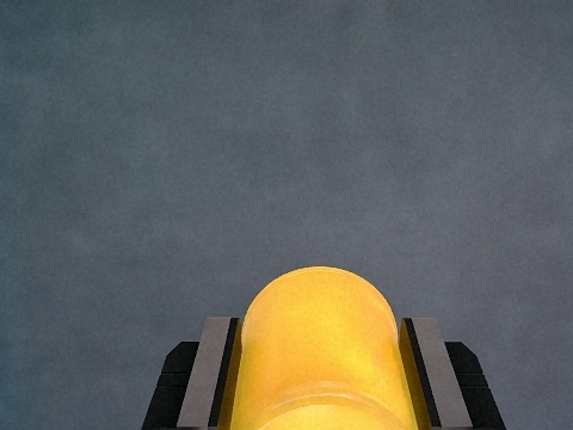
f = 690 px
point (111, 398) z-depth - 0.278 m
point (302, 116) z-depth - 0.263 m
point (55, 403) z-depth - 0.276 m
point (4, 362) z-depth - 0.271 m
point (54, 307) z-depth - 0.269 m
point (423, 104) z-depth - 0.266 m
